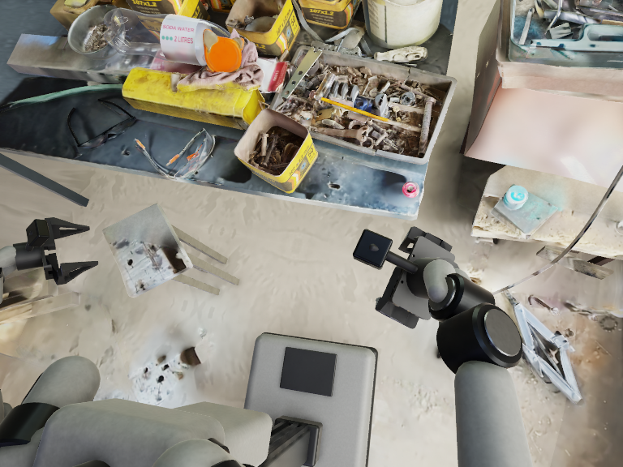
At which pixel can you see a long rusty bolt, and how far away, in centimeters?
(427,112), 90.9 centimeters

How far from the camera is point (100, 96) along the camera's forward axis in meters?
1.154

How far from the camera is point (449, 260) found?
52.7 cm

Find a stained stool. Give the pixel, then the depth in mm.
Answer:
(152, 250), 1370 mm

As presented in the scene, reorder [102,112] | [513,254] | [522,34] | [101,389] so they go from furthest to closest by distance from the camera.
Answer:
[101,389]
[513,254]
[102,112]
[522,34]

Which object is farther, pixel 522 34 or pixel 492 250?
pixel 492 250

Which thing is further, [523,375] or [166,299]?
[166,299]

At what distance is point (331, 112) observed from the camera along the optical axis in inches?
37.88

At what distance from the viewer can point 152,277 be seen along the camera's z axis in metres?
1.340

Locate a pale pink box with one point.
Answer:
(566,117)

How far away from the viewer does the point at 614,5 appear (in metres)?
0.789

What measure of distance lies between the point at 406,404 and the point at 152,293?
4.097ft

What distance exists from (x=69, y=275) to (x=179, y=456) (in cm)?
67.9

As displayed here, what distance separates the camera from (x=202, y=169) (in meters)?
1.017

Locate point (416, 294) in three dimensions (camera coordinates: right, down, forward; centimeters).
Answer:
(14.2, 8.3, 55.1)

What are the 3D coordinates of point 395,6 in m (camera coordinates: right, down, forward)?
(0.177, -0.480, 0.860)

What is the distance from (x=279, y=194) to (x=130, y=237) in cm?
71.4

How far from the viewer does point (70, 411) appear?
0.491 m

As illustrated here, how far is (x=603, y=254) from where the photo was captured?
122.1 centimetres

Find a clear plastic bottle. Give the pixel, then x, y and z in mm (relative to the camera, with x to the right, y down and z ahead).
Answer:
[131,25], at (-432, -498, 976)

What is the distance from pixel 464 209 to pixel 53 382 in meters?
1.613

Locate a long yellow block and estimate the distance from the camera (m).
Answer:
[148, 98], 1.007 m
